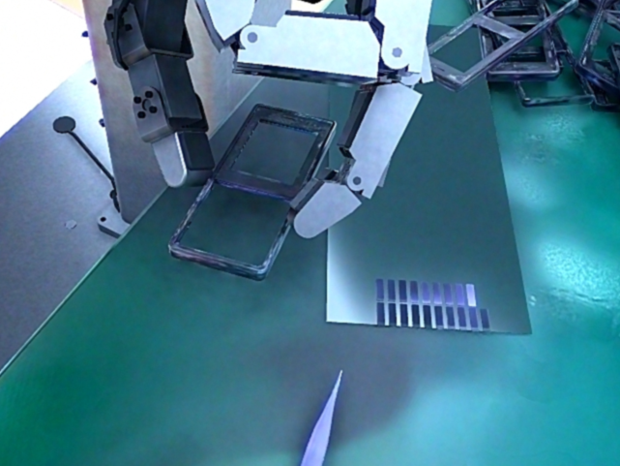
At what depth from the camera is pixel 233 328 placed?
437mm

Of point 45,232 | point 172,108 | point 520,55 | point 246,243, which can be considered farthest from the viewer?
point 45,232

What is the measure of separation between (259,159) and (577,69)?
9.45 inches

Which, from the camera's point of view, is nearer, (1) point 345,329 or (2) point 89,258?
(1) point 345,329

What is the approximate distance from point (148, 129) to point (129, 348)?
11.7 centimetres

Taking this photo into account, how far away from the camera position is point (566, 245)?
49.1cm

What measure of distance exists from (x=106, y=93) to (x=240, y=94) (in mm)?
131

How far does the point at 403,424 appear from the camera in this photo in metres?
0.409

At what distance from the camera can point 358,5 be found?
333 mm

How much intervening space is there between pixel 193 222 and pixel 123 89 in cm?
28.6

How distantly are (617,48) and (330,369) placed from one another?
33.7 centimetres

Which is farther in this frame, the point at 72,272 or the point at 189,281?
the point at 72,272

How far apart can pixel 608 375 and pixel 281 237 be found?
0.642 feet

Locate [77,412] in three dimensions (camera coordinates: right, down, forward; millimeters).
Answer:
(-117, 90, 400)

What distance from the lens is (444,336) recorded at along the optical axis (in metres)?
0.444

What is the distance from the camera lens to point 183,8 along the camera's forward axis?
17.07 inches

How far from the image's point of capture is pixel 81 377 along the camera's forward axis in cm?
41.2

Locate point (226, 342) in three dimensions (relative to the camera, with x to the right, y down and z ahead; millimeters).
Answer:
(-45, 59, 432)

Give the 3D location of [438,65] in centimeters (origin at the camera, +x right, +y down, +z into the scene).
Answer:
(9.3, -12.0, 57.0)

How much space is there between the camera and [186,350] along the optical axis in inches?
16.80

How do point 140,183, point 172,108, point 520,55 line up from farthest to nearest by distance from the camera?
point 140,183
point 520,55
point 172,108

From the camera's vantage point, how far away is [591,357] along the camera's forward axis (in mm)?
442

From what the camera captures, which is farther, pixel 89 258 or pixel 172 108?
pixel 89 258
